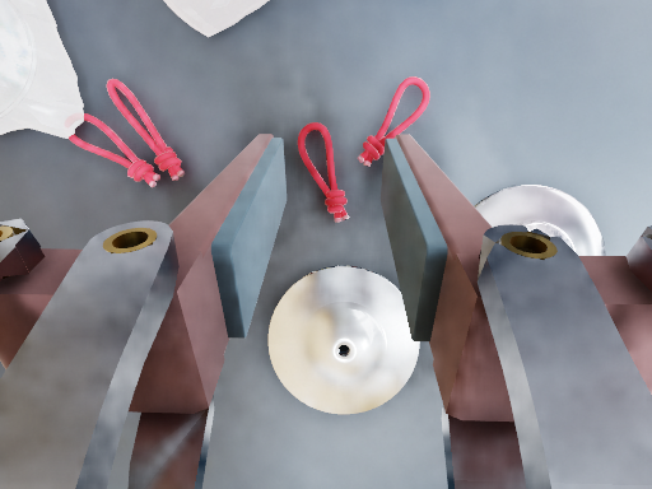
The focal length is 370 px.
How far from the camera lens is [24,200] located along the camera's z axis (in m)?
0.132

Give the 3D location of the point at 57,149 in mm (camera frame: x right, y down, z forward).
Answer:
(-95, -34, 130)

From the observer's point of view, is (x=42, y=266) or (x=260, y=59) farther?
(x=260, y=59)

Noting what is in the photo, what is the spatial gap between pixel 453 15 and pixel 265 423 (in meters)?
0.158

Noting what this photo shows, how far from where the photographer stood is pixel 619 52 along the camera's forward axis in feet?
0.400

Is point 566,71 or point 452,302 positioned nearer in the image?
point 452,302

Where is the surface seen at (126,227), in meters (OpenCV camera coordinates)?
(-0.026, -0.002, 0.047)

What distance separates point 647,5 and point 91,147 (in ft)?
0.630

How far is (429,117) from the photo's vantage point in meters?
0.125

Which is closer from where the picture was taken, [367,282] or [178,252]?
[178,252]

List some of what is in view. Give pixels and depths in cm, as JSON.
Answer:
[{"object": "silver disc", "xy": [380, 341], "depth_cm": 12.4}]

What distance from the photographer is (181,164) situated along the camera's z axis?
129 mm

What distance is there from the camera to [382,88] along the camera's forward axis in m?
0.125

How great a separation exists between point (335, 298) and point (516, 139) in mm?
82

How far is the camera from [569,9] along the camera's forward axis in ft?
0.397

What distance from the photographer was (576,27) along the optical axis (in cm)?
12.1

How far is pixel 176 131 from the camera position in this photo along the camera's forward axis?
128mm

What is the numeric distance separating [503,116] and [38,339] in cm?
13.6
